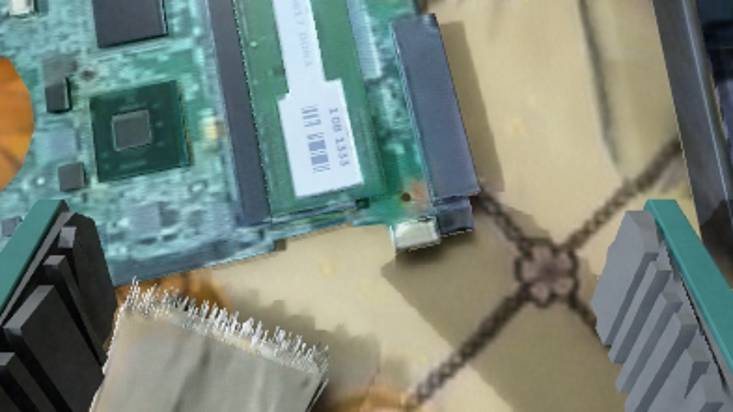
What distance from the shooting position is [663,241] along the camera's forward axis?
0.270 feet

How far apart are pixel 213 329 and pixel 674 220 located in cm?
9.4

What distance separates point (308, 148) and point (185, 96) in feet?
0.116

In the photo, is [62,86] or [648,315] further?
[62,86]

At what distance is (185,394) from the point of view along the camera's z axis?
12.9 cm

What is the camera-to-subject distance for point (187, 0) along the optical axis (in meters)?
0.153

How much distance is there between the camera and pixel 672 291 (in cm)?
7.8

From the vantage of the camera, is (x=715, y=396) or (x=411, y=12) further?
(x=411, y=12)

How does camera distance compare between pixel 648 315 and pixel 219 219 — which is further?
pixel 219 219

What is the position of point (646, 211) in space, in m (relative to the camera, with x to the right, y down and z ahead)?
(0.041, 0.000, 0.087)

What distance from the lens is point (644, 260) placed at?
0.271ft

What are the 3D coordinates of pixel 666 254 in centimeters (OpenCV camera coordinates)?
(4.0, 0.6, 8.0)

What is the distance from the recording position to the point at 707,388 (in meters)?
0.068

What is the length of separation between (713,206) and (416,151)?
0.066 metres

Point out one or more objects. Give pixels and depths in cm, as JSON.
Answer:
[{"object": "green circuit board", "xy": [187, 101], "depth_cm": 14.9}]

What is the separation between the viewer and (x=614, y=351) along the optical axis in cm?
9.3

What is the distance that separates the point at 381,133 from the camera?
0.486ft

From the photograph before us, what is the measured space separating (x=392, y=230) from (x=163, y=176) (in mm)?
58
